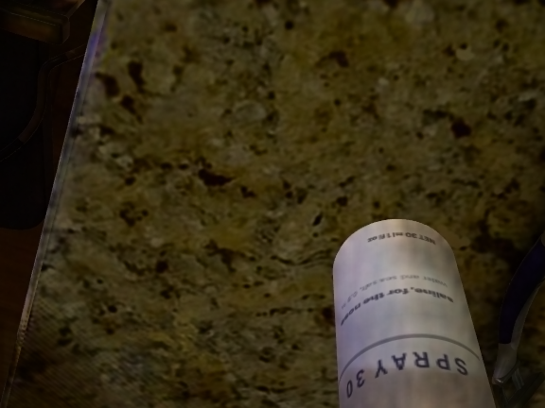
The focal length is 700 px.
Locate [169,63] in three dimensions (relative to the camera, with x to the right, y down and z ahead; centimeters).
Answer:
(-3.9, -5.3, 26.7)

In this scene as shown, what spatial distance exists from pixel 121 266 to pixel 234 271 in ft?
0.171

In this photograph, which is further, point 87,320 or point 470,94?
point 87,320

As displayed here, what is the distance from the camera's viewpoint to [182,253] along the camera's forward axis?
32.0 cm

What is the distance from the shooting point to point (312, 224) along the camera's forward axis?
0.305 meters

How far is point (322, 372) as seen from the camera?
358mm

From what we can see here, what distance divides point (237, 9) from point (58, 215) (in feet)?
0.413

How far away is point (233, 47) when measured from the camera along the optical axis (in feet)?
0.856

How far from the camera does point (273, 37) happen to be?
10.13 inches

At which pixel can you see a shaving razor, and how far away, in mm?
(544, 249), 287 mm

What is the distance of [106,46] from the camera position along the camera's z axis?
26.5cm

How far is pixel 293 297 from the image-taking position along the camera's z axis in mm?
330

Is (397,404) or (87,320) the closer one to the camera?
(397,404)

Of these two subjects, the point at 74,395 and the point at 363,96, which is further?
the point at 74,395

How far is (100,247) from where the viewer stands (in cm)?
32.2

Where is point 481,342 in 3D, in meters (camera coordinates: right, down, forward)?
(0.101, 0.067, 0.337)

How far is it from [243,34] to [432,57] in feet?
0.229
